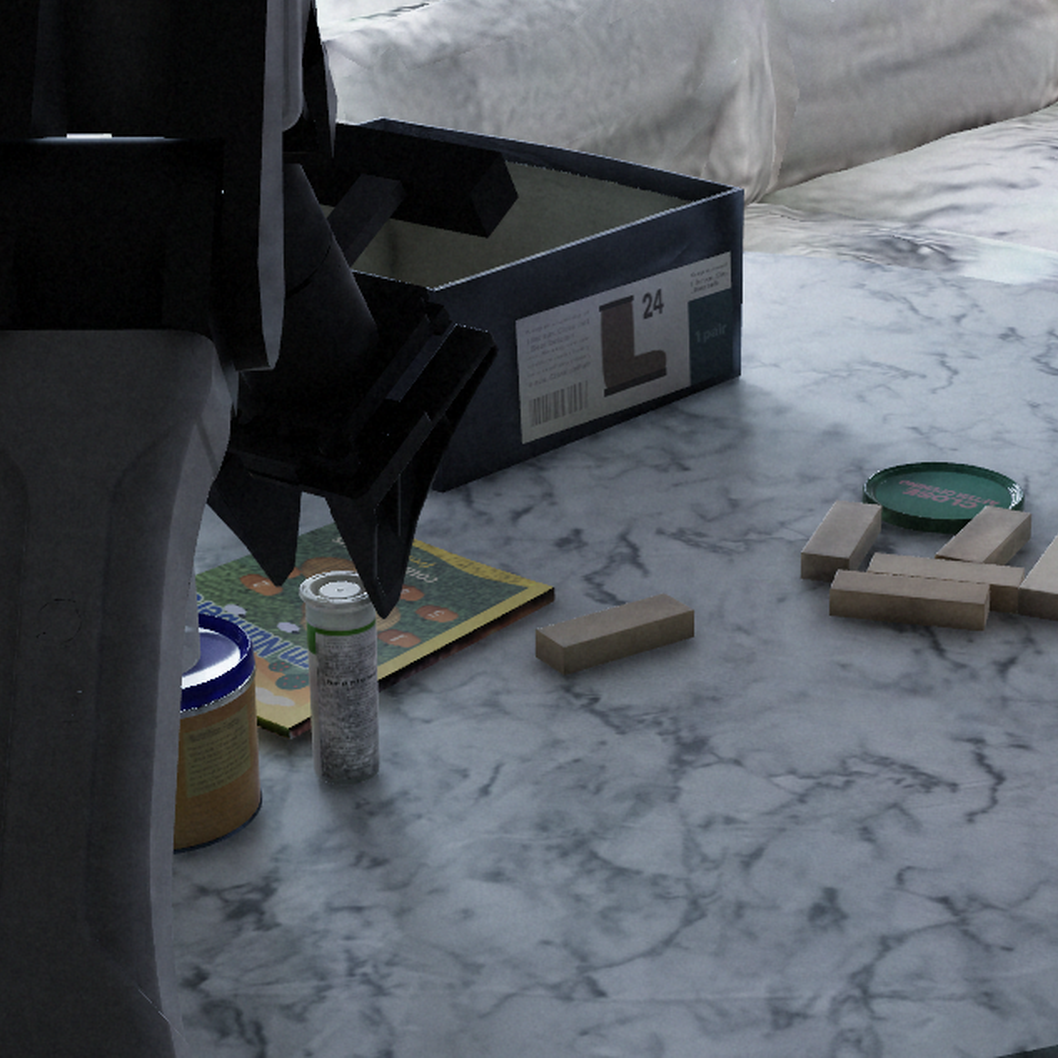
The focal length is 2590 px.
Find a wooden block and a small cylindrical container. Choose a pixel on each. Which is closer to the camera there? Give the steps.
Wooden block: pixel (588, 631), depth ≈ 121.3 cm
Small cylindrical container: pixel (354, 646), depth ≈ 108.1 cm
Comparison: 108.1 < 121.3
Answer: small cylindrical container
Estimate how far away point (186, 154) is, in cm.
68.2
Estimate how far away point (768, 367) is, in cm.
161.5
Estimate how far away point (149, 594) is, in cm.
63.9
